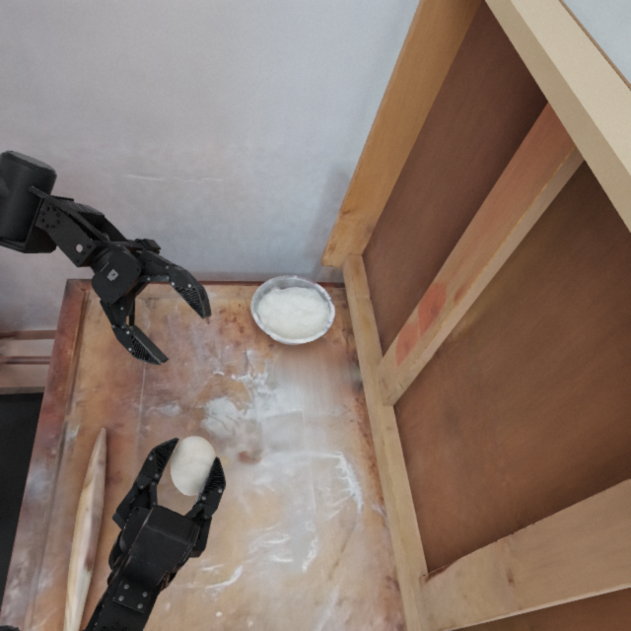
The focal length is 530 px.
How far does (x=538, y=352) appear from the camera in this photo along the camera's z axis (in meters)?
0.504

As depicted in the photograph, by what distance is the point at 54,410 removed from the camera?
0.846 metres

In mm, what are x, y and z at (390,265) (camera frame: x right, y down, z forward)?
(123, -81, 859)

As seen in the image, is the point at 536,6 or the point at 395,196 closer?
the point at 536,6

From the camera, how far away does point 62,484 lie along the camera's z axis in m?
0.767

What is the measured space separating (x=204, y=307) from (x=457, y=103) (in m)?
0.430

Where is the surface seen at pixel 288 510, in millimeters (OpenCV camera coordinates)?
(-41, 292, 793)

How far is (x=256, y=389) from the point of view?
90.2cm

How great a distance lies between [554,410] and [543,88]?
277 mm

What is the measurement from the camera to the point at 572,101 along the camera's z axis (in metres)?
0.393

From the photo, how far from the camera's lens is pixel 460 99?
0.674 metres

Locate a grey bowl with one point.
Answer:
(272,285)

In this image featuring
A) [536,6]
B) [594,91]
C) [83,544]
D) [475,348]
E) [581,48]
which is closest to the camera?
[594,91]

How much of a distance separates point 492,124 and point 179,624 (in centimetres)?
73.2

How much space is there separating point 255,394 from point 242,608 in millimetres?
320

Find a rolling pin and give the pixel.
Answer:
(83, 544)

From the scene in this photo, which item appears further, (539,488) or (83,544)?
(83,544)

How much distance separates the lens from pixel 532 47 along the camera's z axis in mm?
442

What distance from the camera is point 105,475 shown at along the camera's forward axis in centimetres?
78.3
